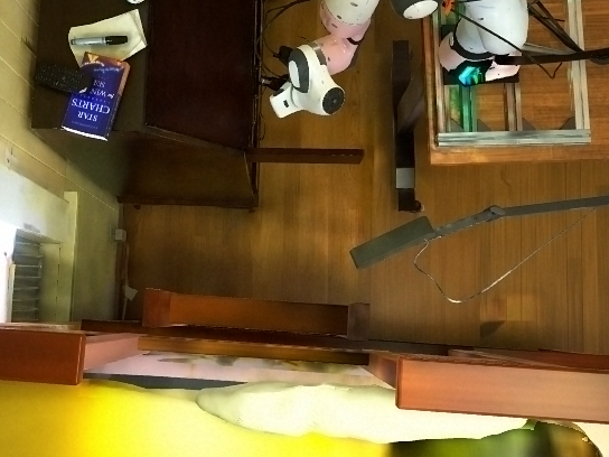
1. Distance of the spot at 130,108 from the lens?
approximately 1.66 metres
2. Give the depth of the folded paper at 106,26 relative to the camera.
approximately 1.68 metres
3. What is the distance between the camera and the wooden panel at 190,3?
approximately 1.79 metres
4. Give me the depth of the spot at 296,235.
approximately 2.70 metres
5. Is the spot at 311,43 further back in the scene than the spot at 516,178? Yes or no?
no
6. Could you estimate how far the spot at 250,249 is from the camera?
approximately 2.69 metres
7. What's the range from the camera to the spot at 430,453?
approximately 0.93 metres
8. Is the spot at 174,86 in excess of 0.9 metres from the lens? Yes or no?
yes
